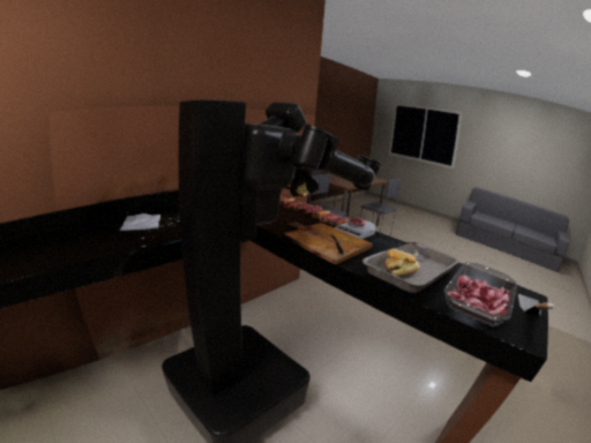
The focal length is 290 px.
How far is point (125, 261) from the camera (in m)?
1.097
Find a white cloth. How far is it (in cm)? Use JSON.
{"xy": [129, 222], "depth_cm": 138.7}
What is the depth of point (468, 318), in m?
0.845
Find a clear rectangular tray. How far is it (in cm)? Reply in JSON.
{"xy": [505, 280], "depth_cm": 102.3}
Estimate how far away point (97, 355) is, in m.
1.524
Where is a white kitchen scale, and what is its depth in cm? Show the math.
Location: (352, 231)
Endpoints: (337, 229), (375, 229)
Size in the image = 375 − 337 = 38 px
Real size ≈ 20.4 cm
Depth = focal length × real size ÷ size in the image = 290 × 20.4 ÷ 38 = 155.7 cm
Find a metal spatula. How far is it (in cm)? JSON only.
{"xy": [526, 301], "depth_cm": 92.6}
